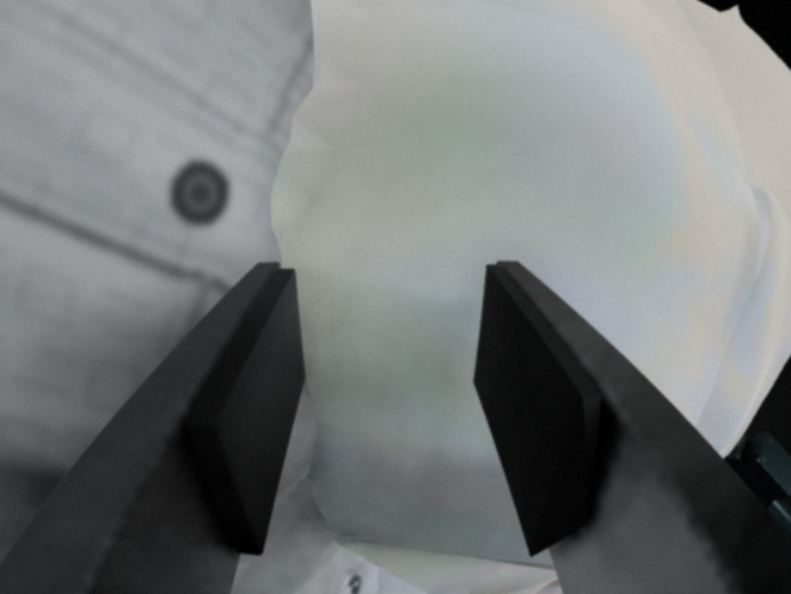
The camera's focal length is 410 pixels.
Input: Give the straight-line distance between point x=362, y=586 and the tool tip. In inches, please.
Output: 7.1 inches
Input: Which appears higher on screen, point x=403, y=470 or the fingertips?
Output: the fingertips
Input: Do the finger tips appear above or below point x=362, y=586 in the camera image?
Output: above
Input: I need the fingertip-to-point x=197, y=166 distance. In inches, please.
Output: 2.3 inches
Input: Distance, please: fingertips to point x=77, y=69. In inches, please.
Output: 3.3 inches
